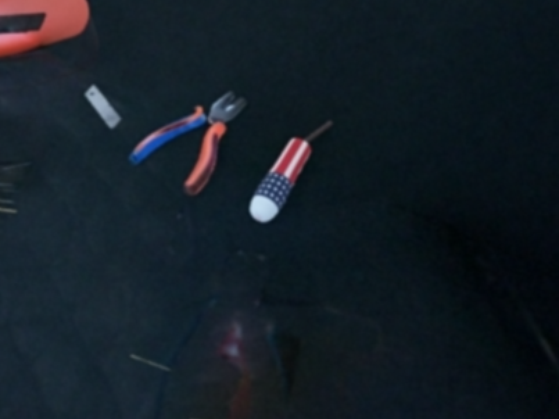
direct distance the flag handled screwdriver at (x=269, y=193)–the pliers at (x=218, y=110) ... 14.2 centimeters.
range to the surface at (x=225, y=121) ... 54.1 centimeters.
d(the surface at (x=97, y=108), the surface at (x=225, y=121)) ... 16.3 centimeters.
the pliers at (x=218, y=110) depth from viewpoint ... 54.3 centimeters.
shallower of the flag handled screwdriver at (x=269, y=193) and the surface at (x=63, y=63) ... The flag handled screwdriver at (x=269, y=193).
the surface at (x=63, y=63) to the surface at (x=85, y=46) straight line ... 3.7 centimeters.
